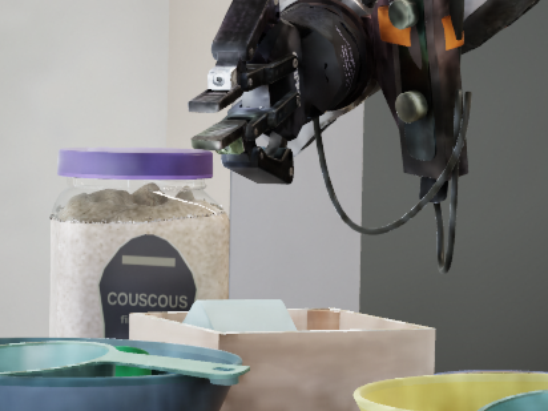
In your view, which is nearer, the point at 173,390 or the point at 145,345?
the point at 173,390

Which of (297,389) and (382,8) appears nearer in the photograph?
(297,389)

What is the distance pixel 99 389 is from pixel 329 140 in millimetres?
2051

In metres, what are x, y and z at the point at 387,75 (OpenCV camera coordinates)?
(0.077, -0.088, 1.941)

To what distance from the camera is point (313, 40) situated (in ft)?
6.25

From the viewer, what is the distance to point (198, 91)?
10.747 ft

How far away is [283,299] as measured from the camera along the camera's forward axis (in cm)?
333.2

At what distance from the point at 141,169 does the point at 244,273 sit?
1.61m

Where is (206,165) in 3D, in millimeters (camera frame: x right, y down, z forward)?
(-40, -24, 1733)

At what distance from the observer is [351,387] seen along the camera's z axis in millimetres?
1570

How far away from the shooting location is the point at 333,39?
1.91 meters

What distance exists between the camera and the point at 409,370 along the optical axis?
158.3 centimetres

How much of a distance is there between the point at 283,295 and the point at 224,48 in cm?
150.6

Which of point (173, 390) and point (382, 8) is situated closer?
point (173, 390)

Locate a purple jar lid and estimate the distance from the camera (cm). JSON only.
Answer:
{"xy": [148, 166], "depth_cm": 170.4}

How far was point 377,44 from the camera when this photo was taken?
76.39 inches

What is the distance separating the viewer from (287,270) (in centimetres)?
333.2

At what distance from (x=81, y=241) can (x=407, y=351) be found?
0.741 ft
